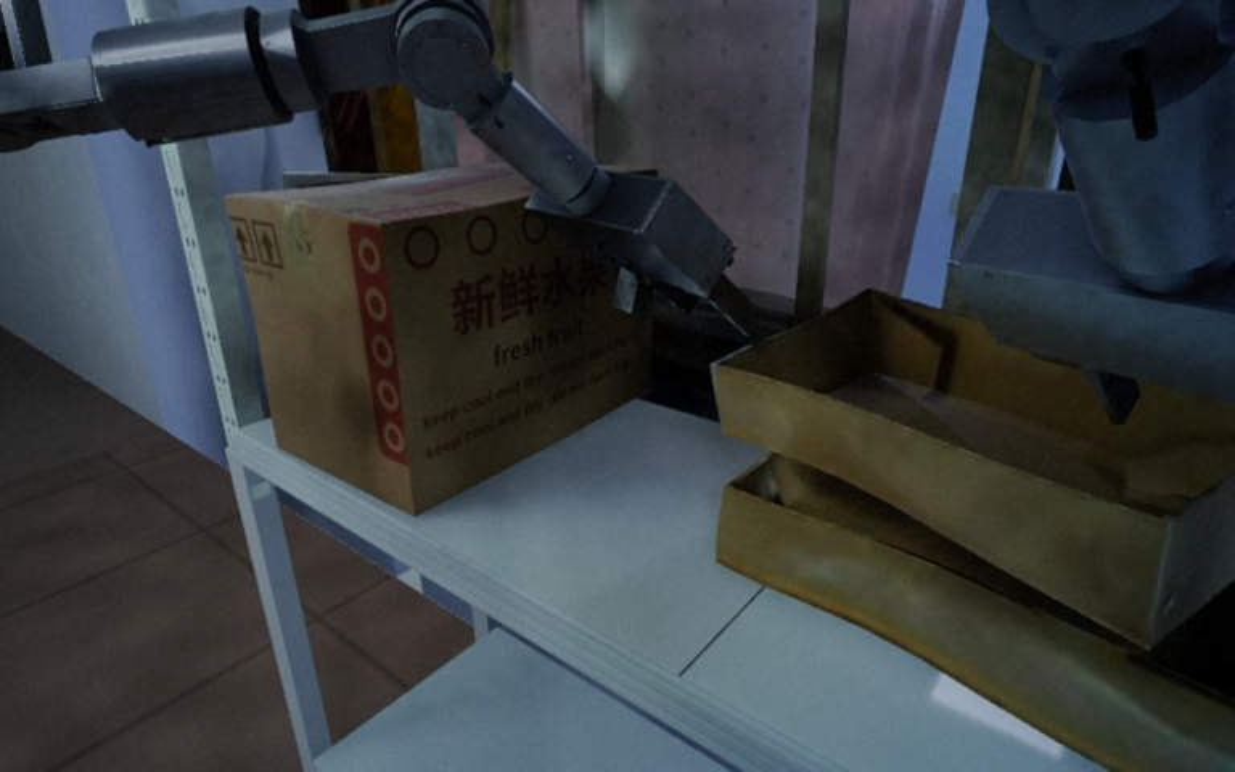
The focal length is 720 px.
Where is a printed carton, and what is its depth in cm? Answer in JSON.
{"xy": [471, 320], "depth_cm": 74.1}
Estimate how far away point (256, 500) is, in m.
1.001
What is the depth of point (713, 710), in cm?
52.6
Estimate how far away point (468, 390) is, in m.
0.762
